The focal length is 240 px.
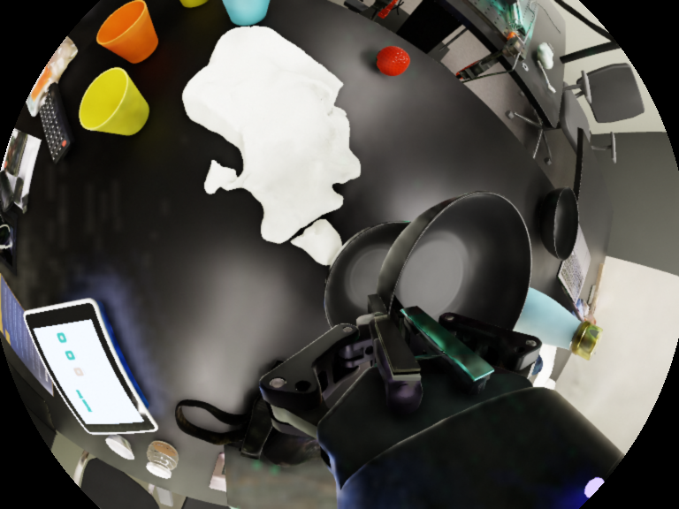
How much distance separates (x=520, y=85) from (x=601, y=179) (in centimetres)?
83.5

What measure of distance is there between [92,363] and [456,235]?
1.779 feet

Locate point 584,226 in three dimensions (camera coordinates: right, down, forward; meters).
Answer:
(0.859, -0.098, 0.525)

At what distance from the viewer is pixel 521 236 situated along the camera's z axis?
0.613 feet

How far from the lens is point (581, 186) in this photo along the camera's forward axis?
0.48 m

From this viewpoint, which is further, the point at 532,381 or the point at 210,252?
the point at 532,381

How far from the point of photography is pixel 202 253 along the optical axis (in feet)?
0.90

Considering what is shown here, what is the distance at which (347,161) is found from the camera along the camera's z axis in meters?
0.27

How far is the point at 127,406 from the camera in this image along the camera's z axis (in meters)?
0.24

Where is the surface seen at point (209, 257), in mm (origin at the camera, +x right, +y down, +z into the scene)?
(-167, 4, 278)

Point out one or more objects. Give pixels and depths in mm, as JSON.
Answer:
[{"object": "white cloth", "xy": [244, 80], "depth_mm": 217}, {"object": "black strap", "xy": [294, 449], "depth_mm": 309}, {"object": "tablet", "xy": [86, 349], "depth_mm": 199}, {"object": "yellow cup", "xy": [112, 106], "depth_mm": 173}, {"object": "red strawberry", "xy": [393, 56], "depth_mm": 239}]

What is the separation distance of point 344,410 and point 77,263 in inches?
17.35

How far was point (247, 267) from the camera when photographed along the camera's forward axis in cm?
29.3

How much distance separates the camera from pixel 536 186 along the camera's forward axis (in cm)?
40.7

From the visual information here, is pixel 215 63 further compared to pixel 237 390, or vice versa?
pixel 237 390

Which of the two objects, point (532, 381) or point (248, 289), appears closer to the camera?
point (248, 289)

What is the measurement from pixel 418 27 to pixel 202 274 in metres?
0.65

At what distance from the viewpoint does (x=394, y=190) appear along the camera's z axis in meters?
0.32
